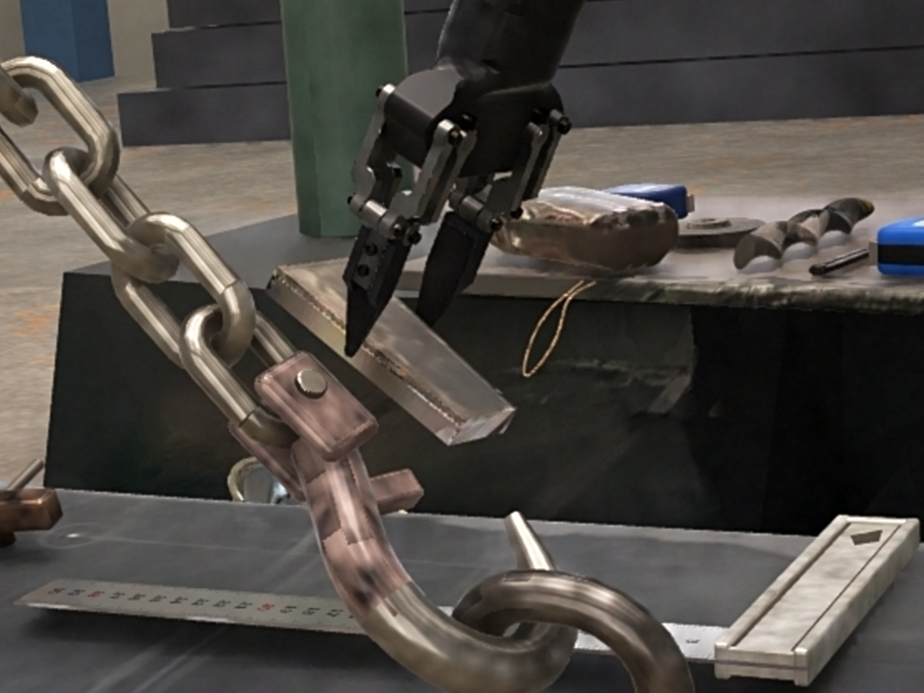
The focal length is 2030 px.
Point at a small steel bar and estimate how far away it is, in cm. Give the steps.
Position in the image: (399, 334)
Opposite edges: (294, 264), (497, 433)
Span in the image = sqrt((497 - 294)^2 + (433 - 264)^2) = 264 px
True span: about 11.8 cm
Depth = focal length * true span / span in the image = 2030 * 11.8 / 264 = 90.7 cm
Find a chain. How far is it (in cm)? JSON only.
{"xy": [321, 459], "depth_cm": 47.8}
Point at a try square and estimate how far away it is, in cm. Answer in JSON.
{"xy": [806, 609], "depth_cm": 55.7}
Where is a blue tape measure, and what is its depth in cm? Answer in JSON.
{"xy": [906, 251], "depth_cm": 126.6}
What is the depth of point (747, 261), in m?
1.347
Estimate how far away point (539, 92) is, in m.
0.837
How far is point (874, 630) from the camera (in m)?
0.566
